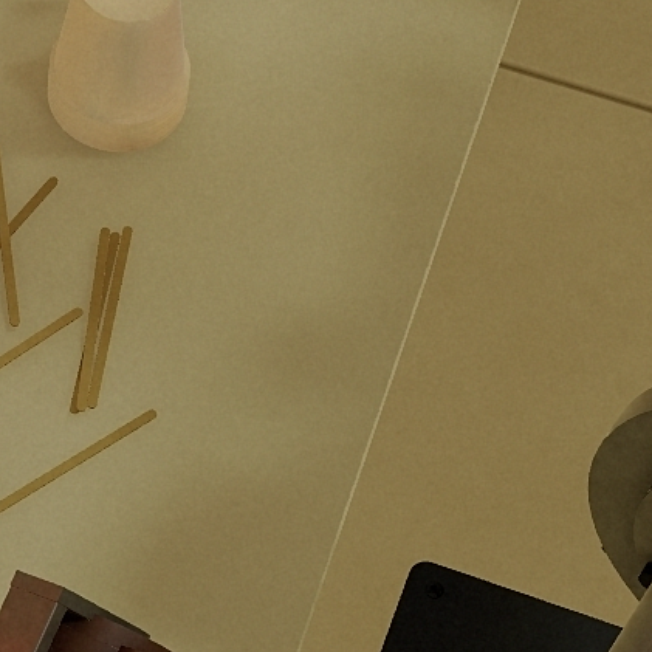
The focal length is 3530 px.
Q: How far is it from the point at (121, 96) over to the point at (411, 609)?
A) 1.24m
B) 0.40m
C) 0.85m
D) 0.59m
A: D
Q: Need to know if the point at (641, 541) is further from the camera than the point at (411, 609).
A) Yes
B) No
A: B
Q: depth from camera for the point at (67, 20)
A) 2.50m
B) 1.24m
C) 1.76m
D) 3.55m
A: C
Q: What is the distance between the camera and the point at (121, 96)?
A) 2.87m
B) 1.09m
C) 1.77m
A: C
